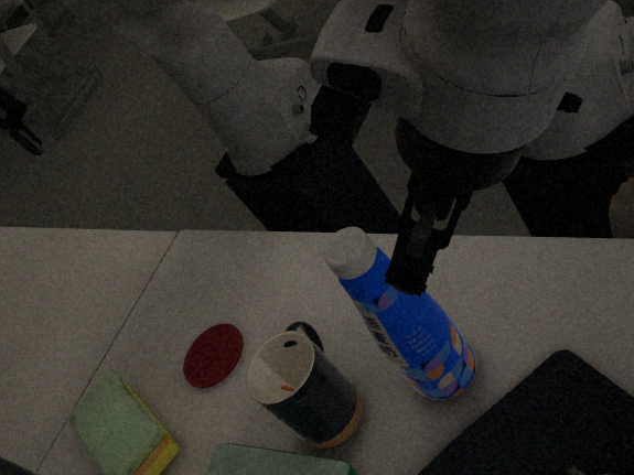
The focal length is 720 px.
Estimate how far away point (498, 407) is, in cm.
64.4
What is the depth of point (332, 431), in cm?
70.0
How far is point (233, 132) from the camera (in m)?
1.05
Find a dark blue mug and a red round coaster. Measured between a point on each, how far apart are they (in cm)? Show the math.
Dark blue mug: at (324, 421), depth ≈ 68.9 cm
Red round coaster: at (224, 354), depth ≈ 88.9 cm
Offset across the image ≈ 11.5 cm
Depth offset = 88.9 − 68.9 = 20.0 cm
Total distance = √(offset across the image² + depth offset²) = √(11.5² + 20.0²) = 23.1 cm
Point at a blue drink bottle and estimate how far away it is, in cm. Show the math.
Position in the image: (446, 352)
Opposite edges: (380, 349), (439, 304)
Size in the image = √((439 − 380)² + (349 − 304)²) = 74 px
Physical size ≈ 6.6 cm
Depth = focal length × physical size ÷ size in the image = 720 × 6.6 ÷ 74 = 64.2 cm
